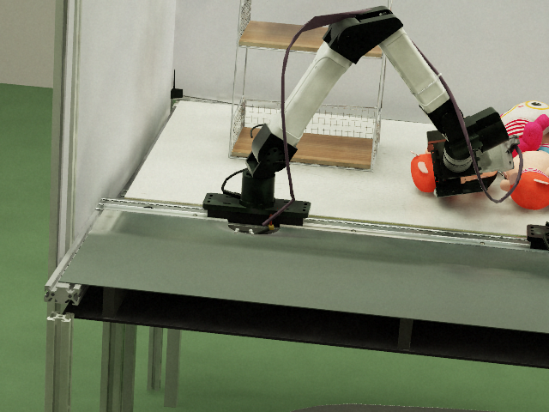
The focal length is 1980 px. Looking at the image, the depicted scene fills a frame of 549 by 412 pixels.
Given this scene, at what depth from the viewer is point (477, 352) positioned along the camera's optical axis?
11.035ft

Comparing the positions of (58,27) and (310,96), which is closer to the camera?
(58,27)

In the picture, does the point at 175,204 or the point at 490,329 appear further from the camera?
the point at 175,204

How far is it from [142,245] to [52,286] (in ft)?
0.811

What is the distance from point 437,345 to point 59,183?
73.7 cm

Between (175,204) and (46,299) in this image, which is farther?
(175,204)

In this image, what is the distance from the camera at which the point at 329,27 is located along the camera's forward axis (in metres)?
3.714

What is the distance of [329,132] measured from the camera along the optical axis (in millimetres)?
4285

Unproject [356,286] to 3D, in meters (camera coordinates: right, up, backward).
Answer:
(0.143, -0.140, -3.461)

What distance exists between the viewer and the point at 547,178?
3.926 meters

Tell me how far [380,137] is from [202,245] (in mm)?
845

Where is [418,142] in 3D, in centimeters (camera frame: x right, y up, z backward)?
(31.4, 13.8, -431.9)

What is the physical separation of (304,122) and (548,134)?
0.669m

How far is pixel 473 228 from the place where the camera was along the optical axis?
3800mm

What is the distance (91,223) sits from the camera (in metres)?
3.692

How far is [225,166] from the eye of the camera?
406.6 cm

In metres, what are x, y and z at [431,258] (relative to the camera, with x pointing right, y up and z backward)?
(0.287, -0.097, -3.619)

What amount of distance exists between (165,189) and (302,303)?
2.070ft

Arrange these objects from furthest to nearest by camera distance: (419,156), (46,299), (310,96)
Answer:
(419,156)
(310,96)
(46,299)

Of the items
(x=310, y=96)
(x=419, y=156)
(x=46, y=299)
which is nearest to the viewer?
(x=46, y=299)

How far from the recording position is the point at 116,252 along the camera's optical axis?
3541 mm

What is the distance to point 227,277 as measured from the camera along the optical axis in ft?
11.351

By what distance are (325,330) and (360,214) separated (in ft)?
1.559
